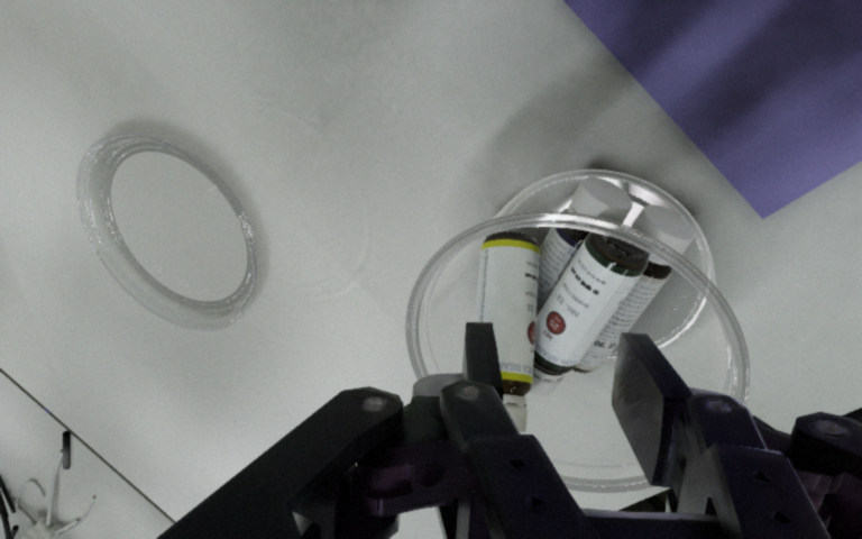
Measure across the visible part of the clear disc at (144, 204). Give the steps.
True size ≈ 12.2 cm
Edges: (88, 148), (249, 309)
Size in the image = √((249 − 88)² + (309 − 148)²) = 228 px
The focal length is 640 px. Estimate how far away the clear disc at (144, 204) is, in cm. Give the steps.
Distance = focal length × true size ÷ size in the image = 640 × 12.2 ÷ 228 = 34.2 cm
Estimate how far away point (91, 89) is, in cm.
33.9
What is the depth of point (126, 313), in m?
0.425
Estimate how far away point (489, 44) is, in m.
0.249
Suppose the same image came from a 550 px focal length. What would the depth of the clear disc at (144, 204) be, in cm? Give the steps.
Distance = focal length × true size ÷ size in the image = 550 × 12.2 ÷ 228 = 29.4 cm
